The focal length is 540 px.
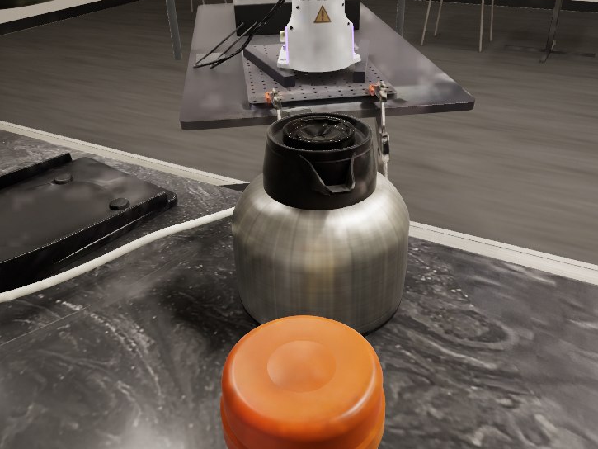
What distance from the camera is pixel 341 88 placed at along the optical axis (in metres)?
1.146

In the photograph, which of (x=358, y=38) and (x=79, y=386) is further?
(x=358, y=38)

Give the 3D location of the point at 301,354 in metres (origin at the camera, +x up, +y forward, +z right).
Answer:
(-0.057, 0.239, 0.001)

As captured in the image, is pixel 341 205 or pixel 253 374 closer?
pixel 253 374

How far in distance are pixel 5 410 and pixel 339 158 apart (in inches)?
13.01

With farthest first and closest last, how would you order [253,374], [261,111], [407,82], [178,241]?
1. [407,82]
2. [261,111]
3. [178,241]
4. [253,374]

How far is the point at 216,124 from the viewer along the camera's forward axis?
105.4 cm

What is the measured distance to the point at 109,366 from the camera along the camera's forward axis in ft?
1.535

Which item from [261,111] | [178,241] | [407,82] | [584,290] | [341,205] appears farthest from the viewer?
[407,82]

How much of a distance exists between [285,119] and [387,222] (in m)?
0.130

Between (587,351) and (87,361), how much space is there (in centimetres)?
43.3

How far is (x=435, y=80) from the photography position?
3.995 ft

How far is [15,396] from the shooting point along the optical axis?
17.46 inches

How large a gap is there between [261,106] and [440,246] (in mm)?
597

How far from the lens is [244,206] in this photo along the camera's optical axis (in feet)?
1.563

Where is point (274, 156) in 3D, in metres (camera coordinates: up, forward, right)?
(0.056, 0.444, -0.020)

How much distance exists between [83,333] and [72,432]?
0.112 m

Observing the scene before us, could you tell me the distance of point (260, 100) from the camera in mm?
1100

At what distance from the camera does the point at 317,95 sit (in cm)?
111.5

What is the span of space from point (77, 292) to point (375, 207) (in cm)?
31.7

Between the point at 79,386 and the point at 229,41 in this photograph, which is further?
the point at 229,41

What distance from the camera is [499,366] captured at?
45.6cm

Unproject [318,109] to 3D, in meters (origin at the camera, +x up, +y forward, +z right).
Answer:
(0.229, 1.083, 0.039)
